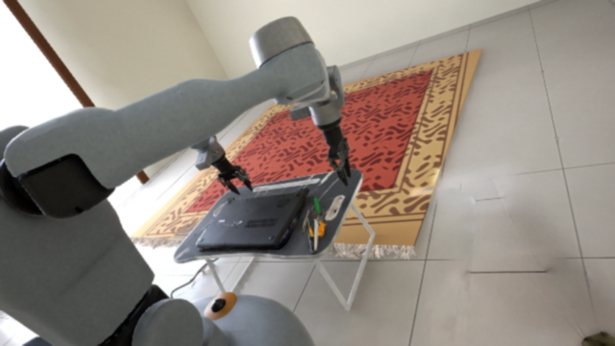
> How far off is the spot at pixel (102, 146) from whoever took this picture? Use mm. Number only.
479
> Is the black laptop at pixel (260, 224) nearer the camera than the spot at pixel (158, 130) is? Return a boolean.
False
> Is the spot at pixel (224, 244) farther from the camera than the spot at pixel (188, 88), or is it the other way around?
spot at pixel (224, 244)
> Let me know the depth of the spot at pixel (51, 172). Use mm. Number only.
471
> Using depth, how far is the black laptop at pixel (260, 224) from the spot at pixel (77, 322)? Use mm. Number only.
607
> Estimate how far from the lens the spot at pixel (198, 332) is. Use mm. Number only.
753
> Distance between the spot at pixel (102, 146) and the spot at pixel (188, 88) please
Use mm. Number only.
132
